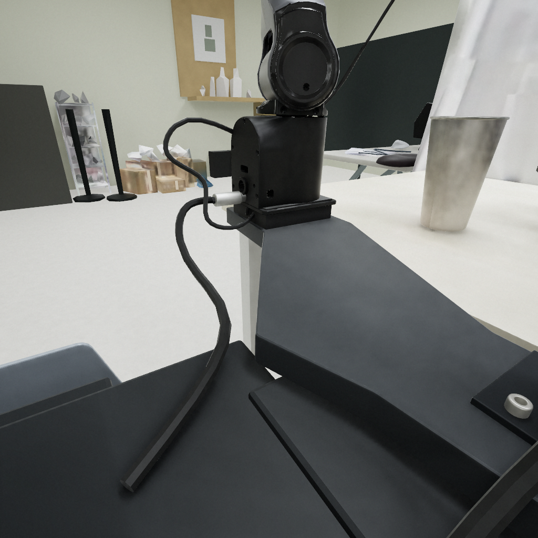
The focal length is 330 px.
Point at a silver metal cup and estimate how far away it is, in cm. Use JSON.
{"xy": [455, 195], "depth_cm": 43.3}
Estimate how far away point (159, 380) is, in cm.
17.2
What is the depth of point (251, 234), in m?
0.347
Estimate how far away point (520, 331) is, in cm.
25.0
